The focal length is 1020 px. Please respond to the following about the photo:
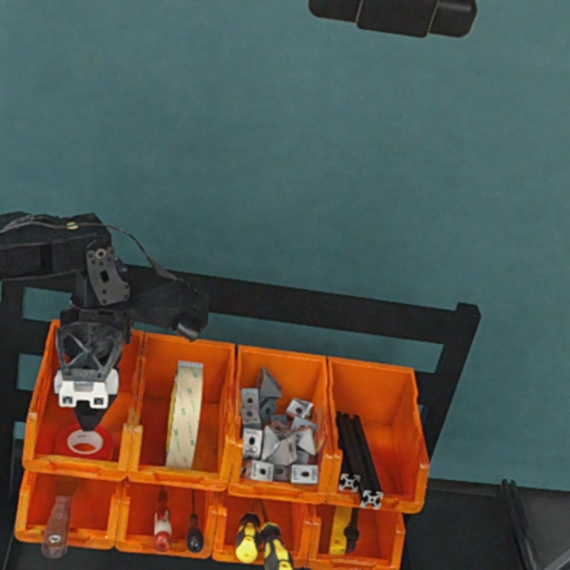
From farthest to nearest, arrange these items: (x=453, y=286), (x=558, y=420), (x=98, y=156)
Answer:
(x=558, y=420)
(x=453, y=286)
(x=98, y=156)

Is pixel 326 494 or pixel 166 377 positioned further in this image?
pixel 166 377

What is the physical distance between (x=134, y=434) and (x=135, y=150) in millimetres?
364

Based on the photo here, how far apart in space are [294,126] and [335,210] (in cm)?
12.7

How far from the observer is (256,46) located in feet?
3.803

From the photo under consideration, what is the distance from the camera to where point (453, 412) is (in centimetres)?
145.7

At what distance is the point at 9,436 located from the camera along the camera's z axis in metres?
1.219

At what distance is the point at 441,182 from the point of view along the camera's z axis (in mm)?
1263

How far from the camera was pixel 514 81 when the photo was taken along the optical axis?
1199mm

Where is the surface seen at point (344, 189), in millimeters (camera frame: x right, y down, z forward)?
(74, -118, 1262)

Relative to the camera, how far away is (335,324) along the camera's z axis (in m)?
1.154

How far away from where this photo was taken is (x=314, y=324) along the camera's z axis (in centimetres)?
115.2

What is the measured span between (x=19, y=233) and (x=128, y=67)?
0.308 m

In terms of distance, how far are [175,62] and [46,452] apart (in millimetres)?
459

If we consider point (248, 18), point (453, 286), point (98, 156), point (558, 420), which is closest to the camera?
point (248, 18)

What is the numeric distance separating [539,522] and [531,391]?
0.203 m

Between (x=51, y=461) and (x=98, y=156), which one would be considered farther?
(x=98, y=156)

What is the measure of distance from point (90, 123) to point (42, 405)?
0.336 meters

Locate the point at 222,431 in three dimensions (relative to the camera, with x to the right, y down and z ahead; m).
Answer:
(-0.070, 0.162, 1.124)

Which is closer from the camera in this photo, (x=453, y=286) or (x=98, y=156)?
(x=98, y=156)

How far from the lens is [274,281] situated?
132.6cm

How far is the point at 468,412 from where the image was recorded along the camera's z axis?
4.786 ft

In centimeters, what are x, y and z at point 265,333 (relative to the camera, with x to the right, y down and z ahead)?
(-2.6, 6.5, 136.9)
